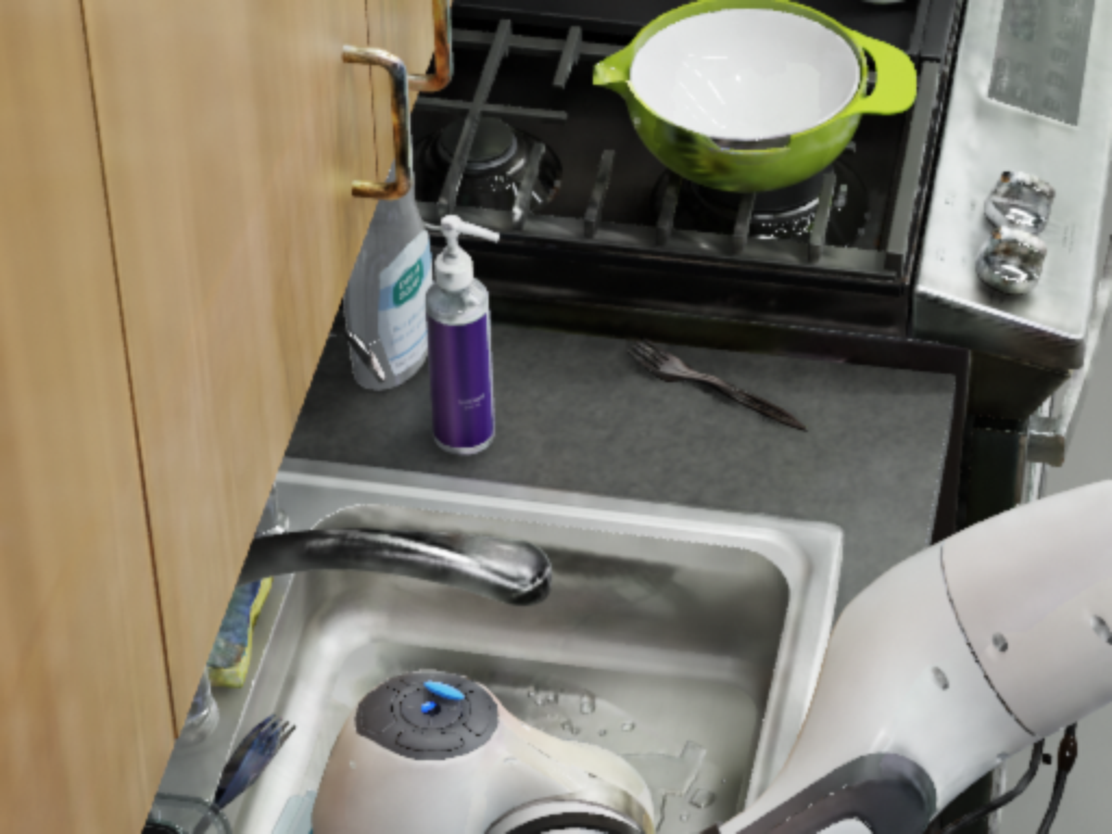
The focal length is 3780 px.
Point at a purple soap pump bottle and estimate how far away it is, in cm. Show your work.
Pixel: (465, 387)
Opposite edges: (430, 369), (492, 365)
Size in pixels = √((492 - 430)² + (369 - 365)²) = 62 px
Real size ≈ 4.6 cm
Distance = focal length × real size / size in pixels = 3780 × 4.6 / 62 = 280.5 cm
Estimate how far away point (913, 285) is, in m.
2.915
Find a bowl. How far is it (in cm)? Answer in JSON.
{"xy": [676, 72], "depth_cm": 295.6}
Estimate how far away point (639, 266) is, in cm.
290.3
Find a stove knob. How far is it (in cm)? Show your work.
Pixel: (997, 263)
Opposite edges: (981, 246), (1039, 275)
Size in pixels = √((1039 - 981)² + (275 - 246)²) = 65 px
Real size ≈ 5.0 cm
Distance = focal length × real size / size in pixels = 3780 × 5.0 / 65 = 290.8 cm
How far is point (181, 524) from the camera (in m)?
1.905
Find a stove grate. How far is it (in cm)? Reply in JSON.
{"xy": [813, 259], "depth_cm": 288.1}
